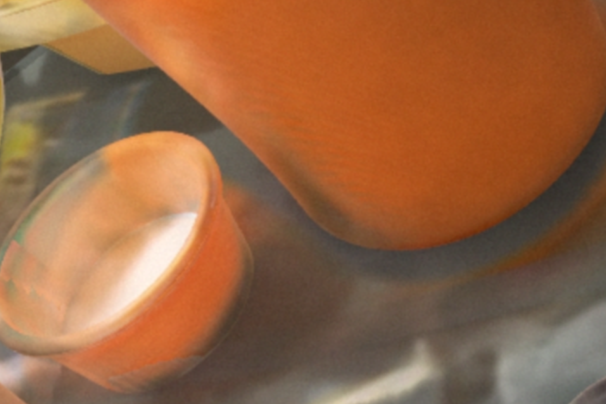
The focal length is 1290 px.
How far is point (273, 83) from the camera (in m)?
0.510
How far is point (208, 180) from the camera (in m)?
0.578
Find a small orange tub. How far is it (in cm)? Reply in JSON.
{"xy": [64, 285], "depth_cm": 64.0}
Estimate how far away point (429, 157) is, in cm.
54.4
